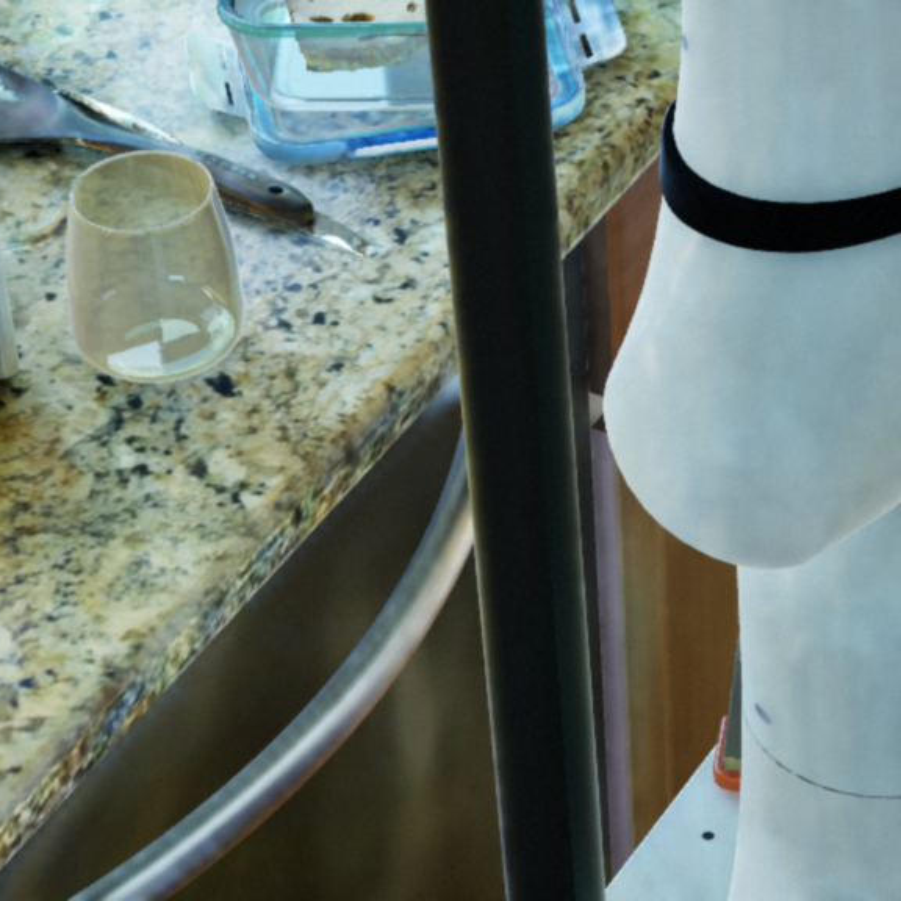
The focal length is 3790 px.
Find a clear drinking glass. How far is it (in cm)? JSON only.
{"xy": [185, 274], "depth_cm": 173.7}
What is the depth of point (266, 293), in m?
1.831
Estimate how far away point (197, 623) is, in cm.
165.8
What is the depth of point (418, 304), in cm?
181.3
